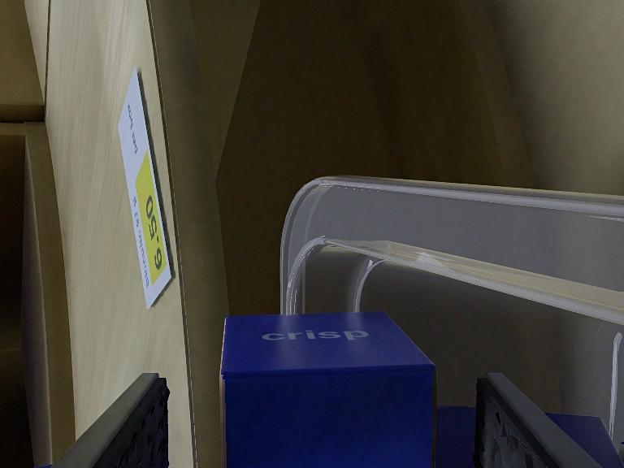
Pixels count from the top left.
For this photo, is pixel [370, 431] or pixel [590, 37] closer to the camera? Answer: Pixel [370, 431]
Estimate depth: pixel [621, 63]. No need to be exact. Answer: Approx. 24 centimetres
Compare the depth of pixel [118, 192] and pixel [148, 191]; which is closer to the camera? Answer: Pixel [148, 191]
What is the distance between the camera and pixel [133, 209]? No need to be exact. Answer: Approx. 25 centimetres
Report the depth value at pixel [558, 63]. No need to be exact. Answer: Approx. 27 centimetres
